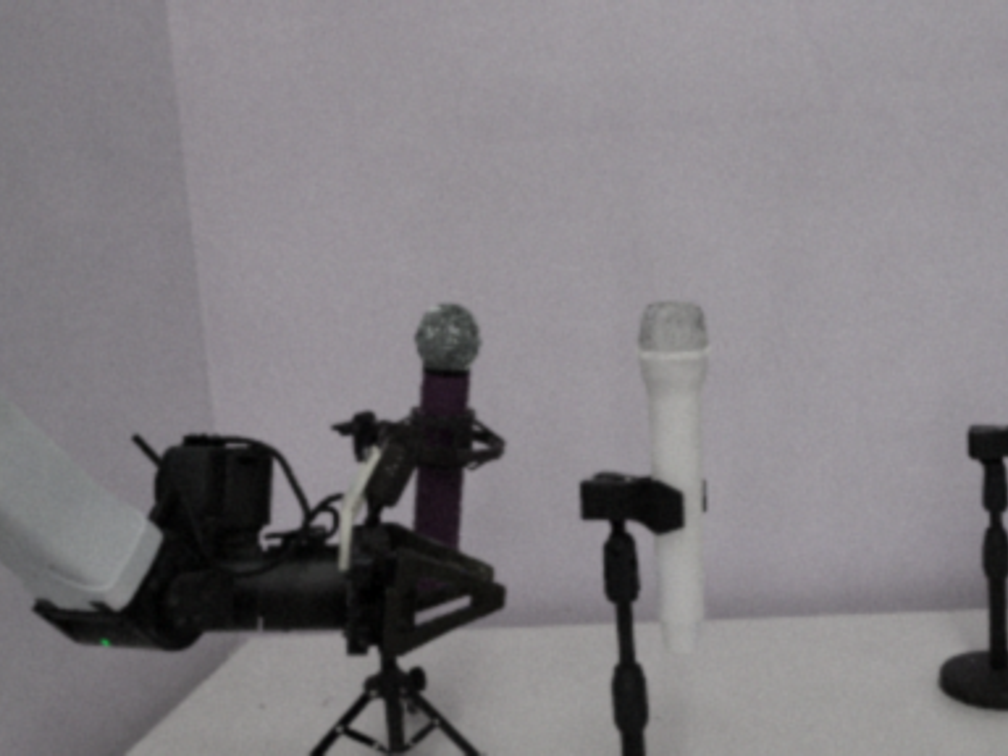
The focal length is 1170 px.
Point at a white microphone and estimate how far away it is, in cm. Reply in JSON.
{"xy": [668, 353], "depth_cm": 73.7}
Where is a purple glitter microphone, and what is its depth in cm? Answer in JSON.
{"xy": [455, 350], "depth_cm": 90.1}
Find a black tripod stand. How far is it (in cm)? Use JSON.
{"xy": [392, 686], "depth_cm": 100.0}
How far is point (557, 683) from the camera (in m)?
1.17
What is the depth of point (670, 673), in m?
1.18
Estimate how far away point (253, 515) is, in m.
0.76
